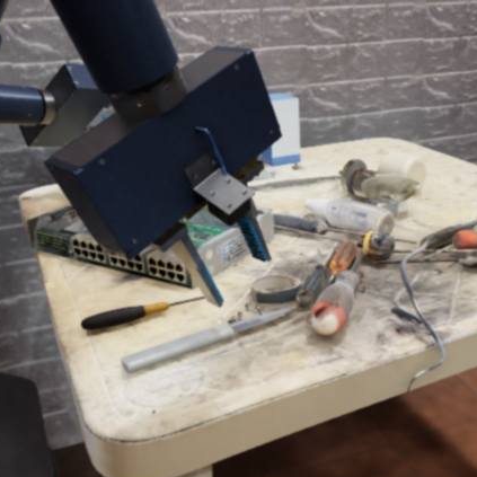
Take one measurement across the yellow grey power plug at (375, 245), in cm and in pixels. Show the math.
Actual size ≈ 4.8 cm
Opposite edges: (357, 243), (394, 248)
Size in the image = √((394 − 357)² + (248 − 243)²) = 37 px
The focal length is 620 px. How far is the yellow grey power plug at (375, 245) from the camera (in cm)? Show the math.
Depth = focal length × actual size / size in the image = 620 × 4.8 / 37 = 80.4 cm
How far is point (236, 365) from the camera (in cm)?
57.8
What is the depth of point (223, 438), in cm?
51.8
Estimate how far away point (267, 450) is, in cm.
148.0
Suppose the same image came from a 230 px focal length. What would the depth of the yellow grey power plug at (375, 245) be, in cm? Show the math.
Depth = focal length × actual size / size in the image = 230 × 4.8 / 37 = 29.8 cm
